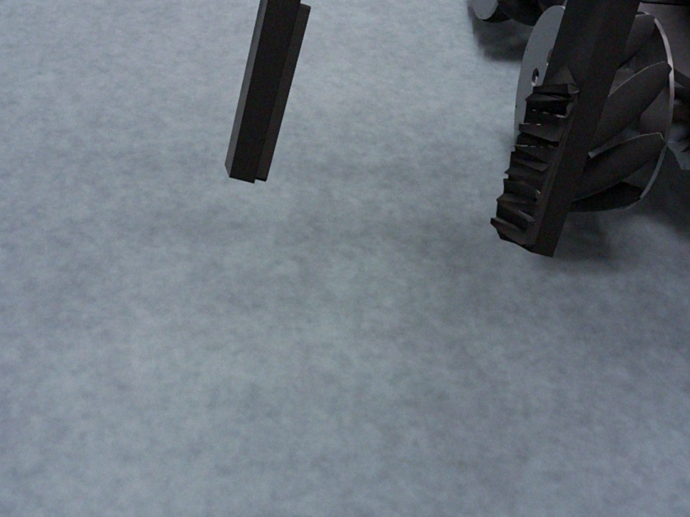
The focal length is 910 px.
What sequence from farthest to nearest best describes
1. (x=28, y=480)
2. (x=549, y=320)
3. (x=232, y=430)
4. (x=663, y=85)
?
(x=549, y=320) > (x=663, y=85) > (x=232, y=430) > (x=28, y=480)

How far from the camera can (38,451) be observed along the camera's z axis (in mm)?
652

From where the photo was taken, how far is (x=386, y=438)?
0.691 metres

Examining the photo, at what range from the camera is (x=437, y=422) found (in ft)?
2.317

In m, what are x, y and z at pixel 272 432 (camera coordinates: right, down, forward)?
(-0.054, 0.130, 0.684)

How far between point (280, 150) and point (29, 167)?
23.5 cm

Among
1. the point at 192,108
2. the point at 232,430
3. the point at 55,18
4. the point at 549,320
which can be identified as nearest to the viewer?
the point at 232,430

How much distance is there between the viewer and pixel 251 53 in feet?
0.792

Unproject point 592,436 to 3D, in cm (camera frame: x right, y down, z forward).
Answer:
(19.3, 13.9, 71.3)

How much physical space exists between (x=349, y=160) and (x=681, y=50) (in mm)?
318

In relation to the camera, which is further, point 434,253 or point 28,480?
point 434,253

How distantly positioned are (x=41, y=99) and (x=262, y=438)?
44.3cm

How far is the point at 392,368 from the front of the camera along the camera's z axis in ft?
2.414

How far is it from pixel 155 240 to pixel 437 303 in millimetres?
252

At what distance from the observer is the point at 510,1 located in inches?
38.24

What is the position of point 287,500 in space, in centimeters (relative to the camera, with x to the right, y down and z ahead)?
(-4.1, 17.2, 64.8)

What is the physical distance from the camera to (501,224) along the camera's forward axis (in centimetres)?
26.6

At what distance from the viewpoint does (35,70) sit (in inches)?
36.91

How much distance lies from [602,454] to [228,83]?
52.9 cm

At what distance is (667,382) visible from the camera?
0.758 metres

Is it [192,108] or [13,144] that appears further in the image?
[192,108]

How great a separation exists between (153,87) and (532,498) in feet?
1.825

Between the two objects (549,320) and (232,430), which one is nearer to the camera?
(232,430)
